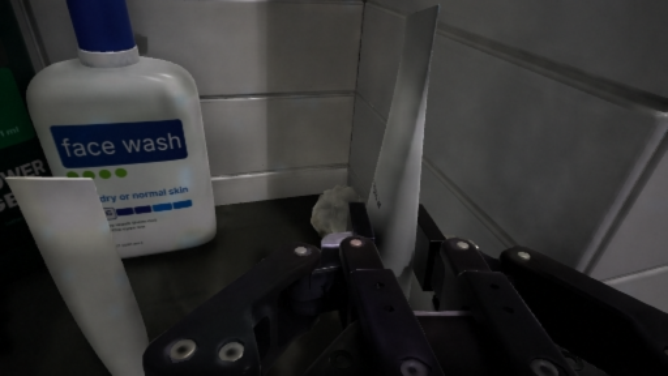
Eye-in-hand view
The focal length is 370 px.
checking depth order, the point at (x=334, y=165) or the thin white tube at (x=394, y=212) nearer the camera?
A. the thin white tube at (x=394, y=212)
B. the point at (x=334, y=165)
A.
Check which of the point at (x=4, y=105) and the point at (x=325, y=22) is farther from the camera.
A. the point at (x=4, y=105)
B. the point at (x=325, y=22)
B.
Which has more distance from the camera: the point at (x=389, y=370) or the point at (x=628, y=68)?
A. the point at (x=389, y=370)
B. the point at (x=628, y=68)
B.
